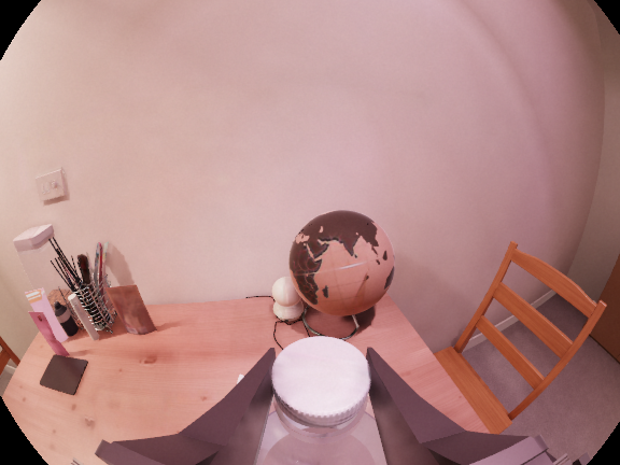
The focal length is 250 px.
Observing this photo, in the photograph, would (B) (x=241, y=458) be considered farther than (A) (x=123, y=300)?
No

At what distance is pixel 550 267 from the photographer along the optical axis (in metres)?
0.474

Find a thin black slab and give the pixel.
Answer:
(78, 365)

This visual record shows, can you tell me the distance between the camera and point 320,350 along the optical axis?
0.336 feet

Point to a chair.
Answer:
[466, 372]

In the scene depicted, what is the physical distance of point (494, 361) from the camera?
1093 mm

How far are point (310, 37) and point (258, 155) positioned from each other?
319mm

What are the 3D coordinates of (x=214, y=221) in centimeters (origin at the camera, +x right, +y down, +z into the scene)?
(-24.2, -2.8, 59.6)

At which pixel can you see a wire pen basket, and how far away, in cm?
[99,326], 51.0 cm

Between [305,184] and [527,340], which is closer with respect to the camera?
[305,184]

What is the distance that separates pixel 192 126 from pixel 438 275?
3.109 ft

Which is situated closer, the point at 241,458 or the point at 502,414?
the point at 241,458

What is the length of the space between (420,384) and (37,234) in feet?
3.445

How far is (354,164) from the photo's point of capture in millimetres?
613

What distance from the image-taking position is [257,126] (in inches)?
20.70

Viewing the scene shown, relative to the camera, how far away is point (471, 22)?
474 millimetres

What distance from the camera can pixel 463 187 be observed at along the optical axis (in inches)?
28.35

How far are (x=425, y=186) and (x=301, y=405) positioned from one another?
0.733 m

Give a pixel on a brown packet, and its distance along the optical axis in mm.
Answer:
(117, 295), 478 mm

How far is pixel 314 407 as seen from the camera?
7.6 cm

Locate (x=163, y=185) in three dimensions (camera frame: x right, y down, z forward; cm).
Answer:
(-36.3, -11.3, 52.8)
